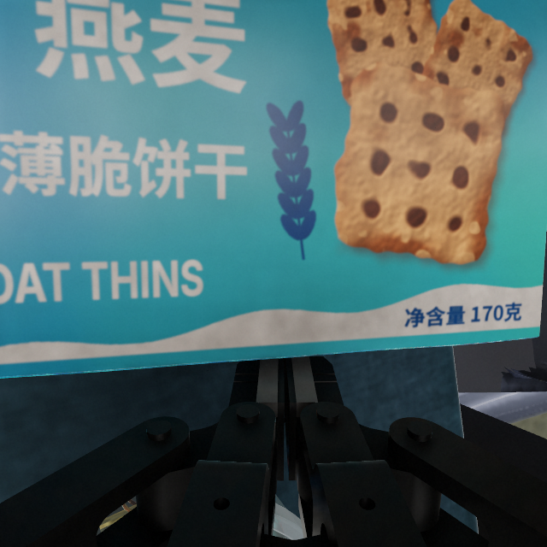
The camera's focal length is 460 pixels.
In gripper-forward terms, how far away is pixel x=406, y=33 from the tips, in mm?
9

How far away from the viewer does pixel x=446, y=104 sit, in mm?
125

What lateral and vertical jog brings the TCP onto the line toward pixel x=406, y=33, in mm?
31 right, then 96 up

